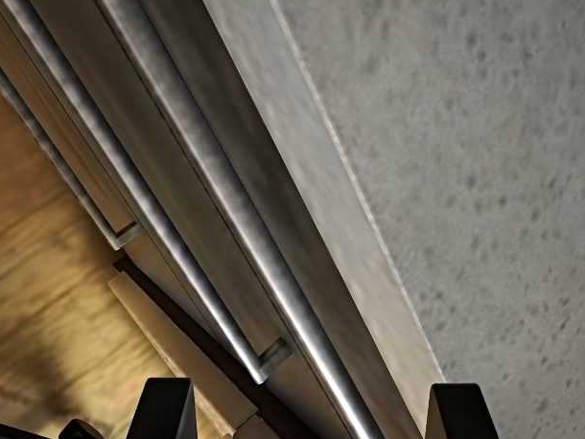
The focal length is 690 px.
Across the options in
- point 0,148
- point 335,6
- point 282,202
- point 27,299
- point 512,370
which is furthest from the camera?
point 27,299

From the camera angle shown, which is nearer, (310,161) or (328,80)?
(328,80)

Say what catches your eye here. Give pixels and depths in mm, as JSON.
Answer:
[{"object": "light brown panel", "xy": [195, 363], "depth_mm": 804}]

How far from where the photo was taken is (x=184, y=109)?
227 mm

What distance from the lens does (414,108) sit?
179 mm

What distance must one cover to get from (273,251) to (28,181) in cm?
83.9

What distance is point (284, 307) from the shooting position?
0.272 meters

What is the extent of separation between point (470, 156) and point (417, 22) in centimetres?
4.3

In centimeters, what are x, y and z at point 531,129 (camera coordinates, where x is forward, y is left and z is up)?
(20.5, -7.2, 2.7)

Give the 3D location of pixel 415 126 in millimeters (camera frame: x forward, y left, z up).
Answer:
(181, -33, 25)

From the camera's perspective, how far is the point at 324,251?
28.9cm

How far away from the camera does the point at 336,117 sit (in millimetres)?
167

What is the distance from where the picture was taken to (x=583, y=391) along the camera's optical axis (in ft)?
0.844

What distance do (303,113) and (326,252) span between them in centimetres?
12.1

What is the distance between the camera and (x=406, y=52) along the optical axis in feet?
0.568

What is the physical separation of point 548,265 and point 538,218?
0.019m

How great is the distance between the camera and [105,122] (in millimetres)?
369

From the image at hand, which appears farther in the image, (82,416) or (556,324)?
(82,416)
